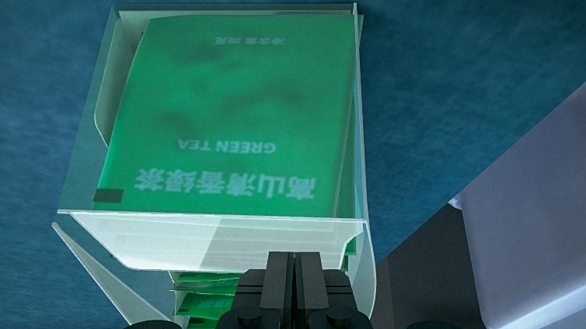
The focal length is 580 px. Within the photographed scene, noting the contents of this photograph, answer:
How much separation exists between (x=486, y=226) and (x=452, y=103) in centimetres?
33.1

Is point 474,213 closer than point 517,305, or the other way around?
point 517,305

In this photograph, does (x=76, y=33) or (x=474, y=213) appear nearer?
(x=76, y=33)

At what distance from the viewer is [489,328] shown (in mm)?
553

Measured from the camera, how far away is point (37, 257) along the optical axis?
429mm

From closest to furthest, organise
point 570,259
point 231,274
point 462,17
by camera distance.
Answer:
point 462,17 < point 231,274 < point 570,259

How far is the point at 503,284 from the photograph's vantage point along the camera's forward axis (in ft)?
1.759

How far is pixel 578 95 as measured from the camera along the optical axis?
0.495 meters

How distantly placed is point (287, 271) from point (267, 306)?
19mm

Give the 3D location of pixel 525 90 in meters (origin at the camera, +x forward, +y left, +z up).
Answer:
(0.271, -0.109, 0.035)

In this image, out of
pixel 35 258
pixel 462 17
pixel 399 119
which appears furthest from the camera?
pixel 35 258

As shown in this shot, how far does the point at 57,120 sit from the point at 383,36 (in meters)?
0.166

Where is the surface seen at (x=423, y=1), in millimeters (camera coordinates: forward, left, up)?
(227, -51, 64)

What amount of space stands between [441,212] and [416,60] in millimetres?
521

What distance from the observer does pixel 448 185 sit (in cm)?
34.3

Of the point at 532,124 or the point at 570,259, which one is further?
the point at 570,259

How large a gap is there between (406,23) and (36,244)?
1.013ft

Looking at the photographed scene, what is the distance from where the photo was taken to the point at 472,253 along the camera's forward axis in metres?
0.593

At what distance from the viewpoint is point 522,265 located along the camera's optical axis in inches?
20.29

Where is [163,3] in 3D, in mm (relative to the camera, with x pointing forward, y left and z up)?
(228, 51, 63)

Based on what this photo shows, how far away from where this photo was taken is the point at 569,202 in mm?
475

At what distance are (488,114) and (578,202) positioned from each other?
230 mm

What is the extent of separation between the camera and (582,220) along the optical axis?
45.8 centimetres
